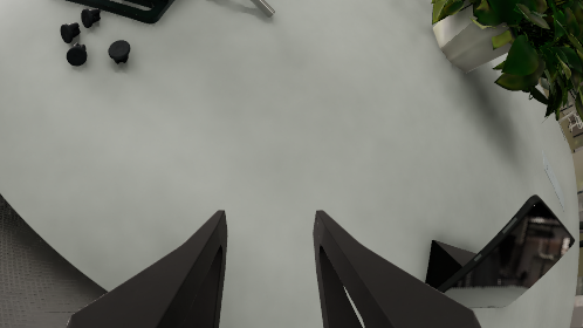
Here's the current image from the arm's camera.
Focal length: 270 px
How far should I advance the hand so its fingertips are level with the black screen @ (491, 279)? Use inches.
approximately 0.7 inches
How far should I advance the hand so its fingertips are level with the green potted plant @ (463, 11)? Use inches.
approximately 11.4 inches
How far should I advance the hand so its fingertips are level with the surface at (313, 4)? Use inches.
approximately 9.9 inches
How far should I advance the hand so its fingertips are level with the surface at (389, 144)? Use inches.
approximately 5.6 inches
How far should I advance the hand so its fingertips are level with the surface at (262, 73)? Use inches.
approximately 6.0 inches
